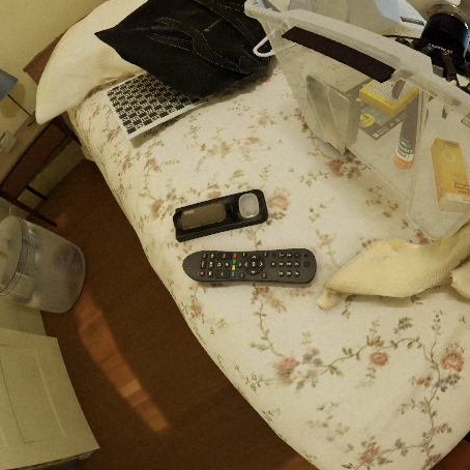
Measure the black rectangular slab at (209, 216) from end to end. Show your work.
Physical size ≈ 14.8 cm
Endpoints: (174, 225), (265, 204)
Size in the image = √((265 - 174)² + (225 - 204)²) = 93 px
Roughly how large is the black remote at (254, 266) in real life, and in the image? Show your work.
Physical size ≈ 18.9 cm
Endpoints: (182, 266), (316, 266)
Size in the image = 316 - 182 = 134 px
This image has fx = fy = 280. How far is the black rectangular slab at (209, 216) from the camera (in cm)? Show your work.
Distance from the camera = focal length · physical size / size in the image = 280 · 14.8 / 93 = 44.6 cm
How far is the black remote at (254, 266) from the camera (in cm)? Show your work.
Distance from the camera = focal length · physical size / size in the image = 280 · 18.9 / 134 = 39.5 cm
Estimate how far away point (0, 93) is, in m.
1.00
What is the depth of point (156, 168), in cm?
53.5
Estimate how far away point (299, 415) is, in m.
0.32
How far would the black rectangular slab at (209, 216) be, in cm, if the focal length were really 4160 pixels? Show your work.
Distance from the camera = focal length · physical size / size in the image = 4160 · 14.8 / 93 = 662.0 cm
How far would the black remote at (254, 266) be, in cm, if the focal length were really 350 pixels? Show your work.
Distance from the camera = focal length · physical size / size in the image = 350 · 18.9 / 134 = 49.4 cm
